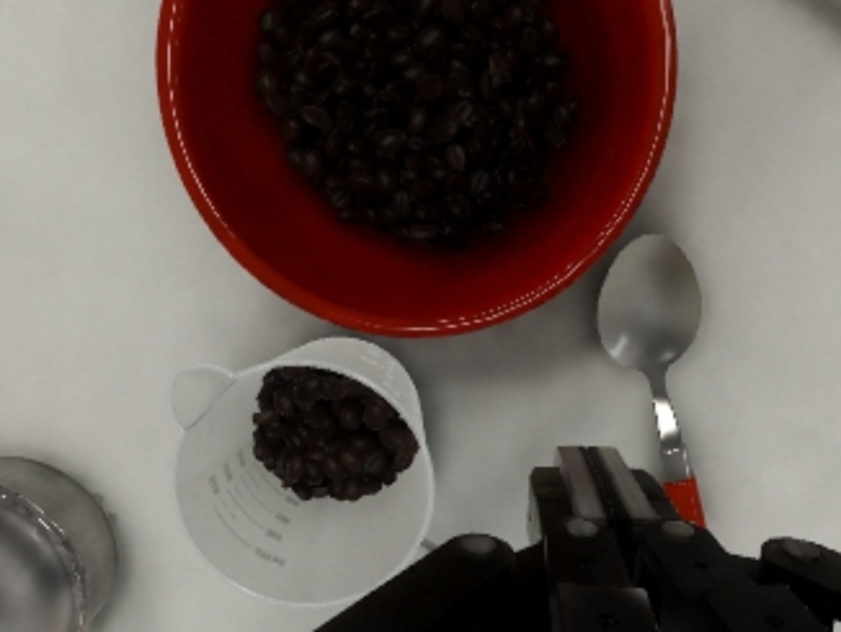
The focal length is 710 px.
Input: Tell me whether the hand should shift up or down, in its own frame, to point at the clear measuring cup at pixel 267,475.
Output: Down.
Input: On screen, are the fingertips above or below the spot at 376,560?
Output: Above.
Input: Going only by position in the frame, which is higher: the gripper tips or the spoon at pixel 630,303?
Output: The spoon at pixel 630,303.
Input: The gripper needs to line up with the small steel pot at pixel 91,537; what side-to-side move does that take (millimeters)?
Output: 181 mm left.
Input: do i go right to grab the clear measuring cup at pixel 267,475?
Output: No.
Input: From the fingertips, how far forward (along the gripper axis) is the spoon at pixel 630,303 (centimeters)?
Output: 12.5 cm.
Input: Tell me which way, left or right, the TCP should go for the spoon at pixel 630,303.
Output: Right.
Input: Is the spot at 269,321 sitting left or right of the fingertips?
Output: Left.
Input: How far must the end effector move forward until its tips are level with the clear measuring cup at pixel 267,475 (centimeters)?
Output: 10.8 cm.
